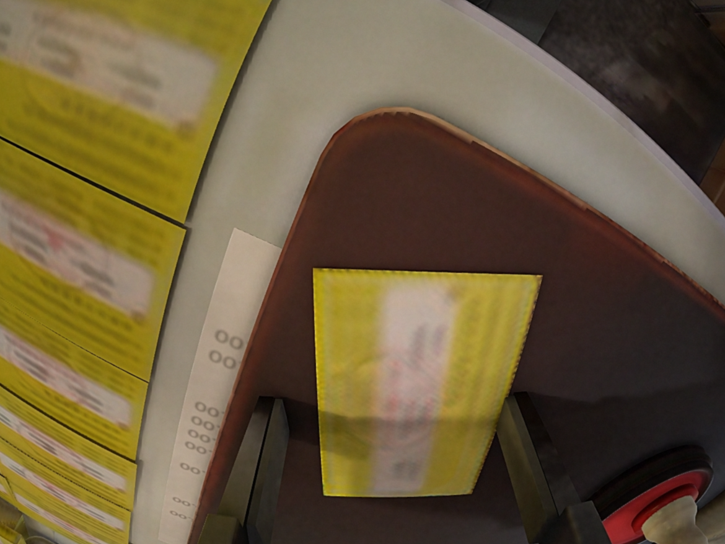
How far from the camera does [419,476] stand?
125mm

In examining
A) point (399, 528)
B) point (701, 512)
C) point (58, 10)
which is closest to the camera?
point (58, 10)

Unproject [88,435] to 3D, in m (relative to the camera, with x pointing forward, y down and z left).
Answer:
(0.127, 0.065, 0.108)

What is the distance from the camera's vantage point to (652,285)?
9.4 cm

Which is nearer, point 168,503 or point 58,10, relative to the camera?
point 58,10

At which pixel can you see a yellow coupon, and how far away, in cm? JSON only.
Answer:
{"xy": [103, 239], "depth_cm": 9.0}

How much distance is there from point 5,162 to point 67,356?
64mm

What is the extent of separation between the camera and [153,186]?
84mm

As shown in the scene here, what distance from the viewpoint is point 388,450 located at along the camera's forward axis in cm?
11.9

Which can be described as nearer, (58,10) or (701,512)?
(58,10)

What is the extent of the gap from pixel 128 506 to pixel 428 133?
0.202 m

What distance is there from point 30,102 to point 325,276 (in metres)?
0.089

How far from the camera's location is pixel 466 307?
9.5cm

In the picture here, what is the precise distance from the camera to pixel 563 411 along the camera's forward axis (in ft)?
0.375

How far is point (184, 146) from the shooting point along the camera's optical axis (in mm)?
80

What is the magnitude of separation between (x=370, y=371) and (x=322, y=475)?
0.050 metres

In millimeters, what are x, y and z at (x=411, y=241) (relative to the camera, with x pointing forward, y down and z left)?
(89, -7, -11)

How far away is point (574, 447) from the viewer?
0.124m
